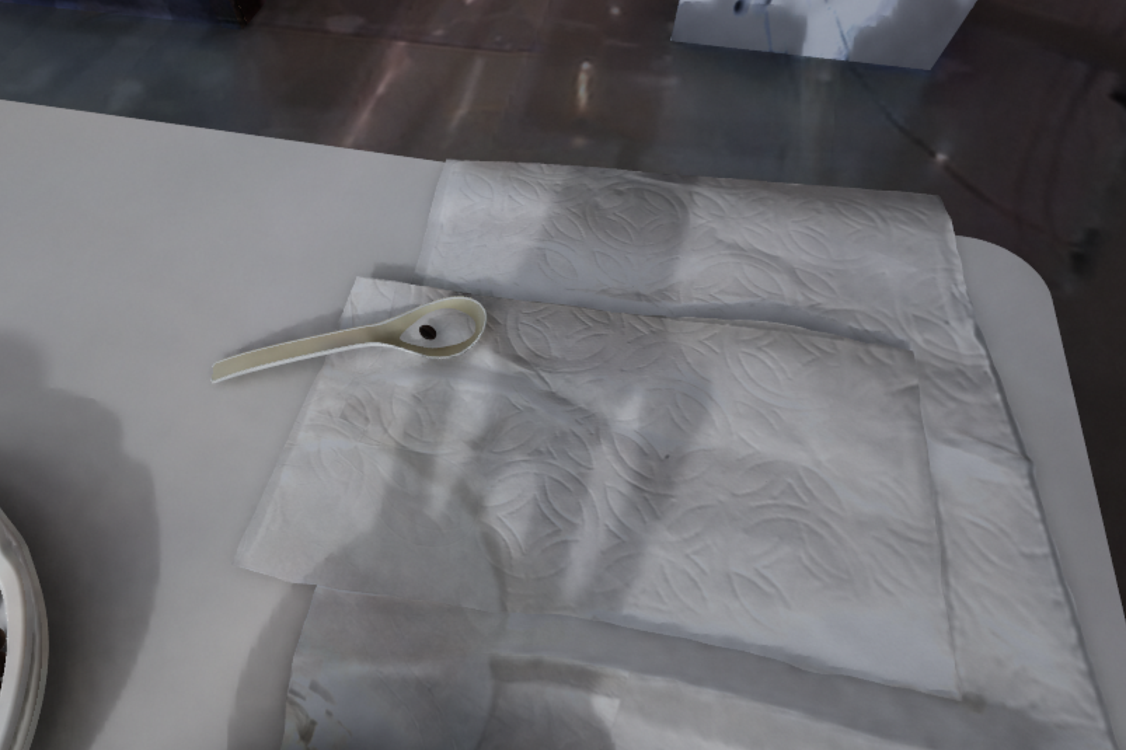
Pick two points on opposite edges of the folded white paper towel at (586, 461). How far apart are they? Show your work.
True size ≈ 28.2 cm
Endpoints: (300, 411), (934, 523)
Size in the image = √((934 - 300)² + (523 - 411)²) = 644 px
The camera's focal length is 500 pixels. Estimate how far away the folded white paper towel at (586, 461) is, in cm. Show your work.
Distance from the camera = focal length · true size / size in the image = 500 · 28.2 / 644 = 21.9 cm
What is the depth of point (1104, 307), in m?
1.11
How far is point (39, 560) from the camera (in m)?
0.22
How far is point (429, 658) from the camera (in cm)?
18.8
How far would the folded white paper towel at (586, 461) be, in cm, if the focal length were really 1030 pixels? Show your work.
Distance from the camera = focal length · true size / size in the image = 1030 · 28.2 / 644 = 45.1 cm
